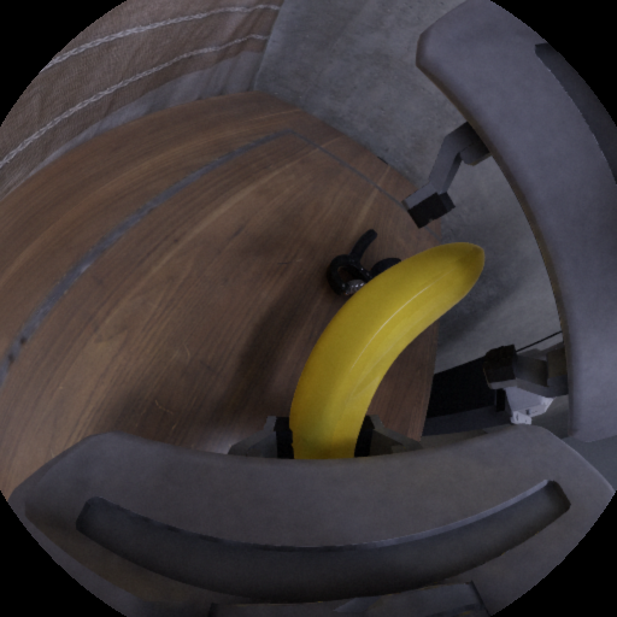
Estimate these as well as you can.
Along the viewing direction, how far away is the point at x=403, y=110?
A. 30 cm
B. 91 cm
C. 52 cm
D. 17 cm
C
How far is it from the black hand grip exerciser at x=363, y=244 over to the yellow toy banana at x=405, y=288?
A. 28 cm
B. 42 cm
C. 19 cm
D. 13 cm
A
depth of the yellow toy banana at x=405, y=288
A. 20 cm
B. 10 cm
B
